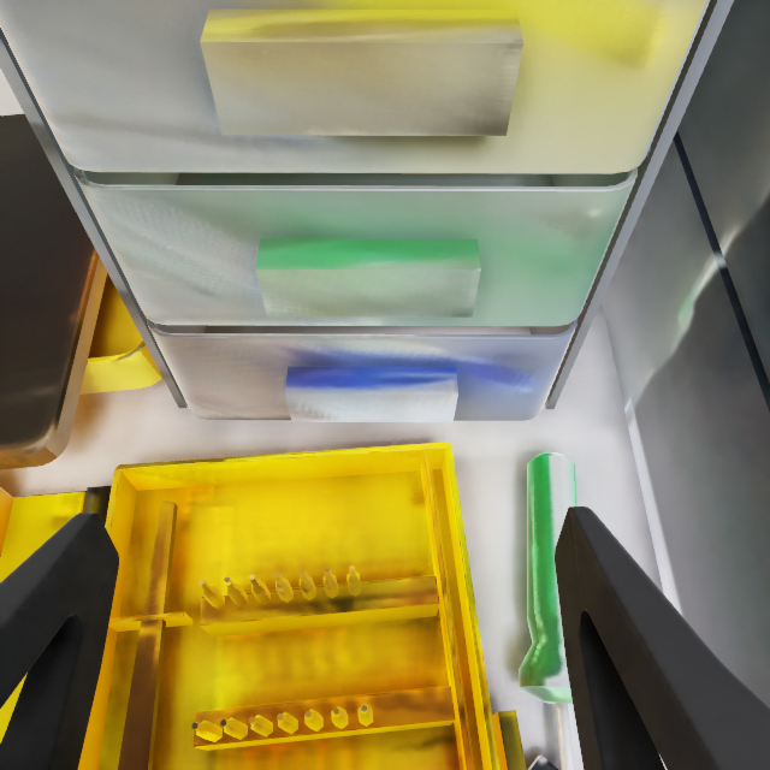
| fingertip-to-point at 446,385 lateral offset | 1in right |
| remaining stroke from the jaw tips to the point at 379,658 | 1in |
| fingertip-to-point at 313,18 distance | 3in |
